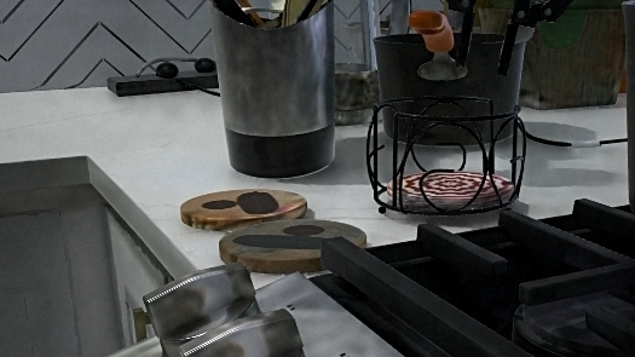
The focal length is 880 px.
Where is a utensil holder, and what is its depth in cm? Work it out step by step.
Location: (300, 127)
Endpoints: (271, 29), (271, 178)
Size in the image = 178 − 29 = 149 px
Actual size ≈ 13.5 cm
Depth = focal length × actual size ÷ size in the image = 880 × 13.5 ÷ 149 = 79.7 cm
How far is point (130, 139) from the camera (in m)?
1.02
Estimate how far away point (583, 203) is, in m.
0.59
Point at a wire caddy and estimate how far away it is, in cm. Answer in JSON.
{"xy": [489, 166], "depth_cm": 64.6}
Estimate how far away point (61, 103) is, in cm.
131.9
